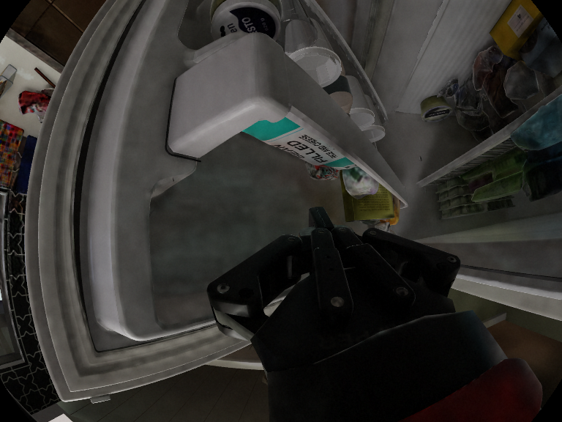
Question: How far back from the lens is the surface at (224,216)? (in millimetres) Reply in plain English.
Answer: It's roughly 214 mm from the lens.

Question: Estimate how far the crumpled bag at pixel (465,104) lies from the surface at (224,216) in the physical scene. (in millimetres) Reply in plain English.
Answer: Around 723 mm, point to point.

Question: What depth would a depth sensor at the camera report for the crumpled bag at pixel (465,104)? (in millimetres) Reply in plain English.
Answer: Close to 458 mm.

Question: Could you estimate how far the surface at (144,379) is from the camera? (in millimetres) Reply in plain English.
Answer: 117 mm from the camera.

Question: For the surface at (442,101) and the surface at (109,78), which is farther from the camera? Reply in plain English.
Answer: The surface at (442,101) is deeper.

Question: In this picture, how far from the camera is the surface at (273,34)? (in millimetres) Reply in plain English.
Answer: Around 188 mm.

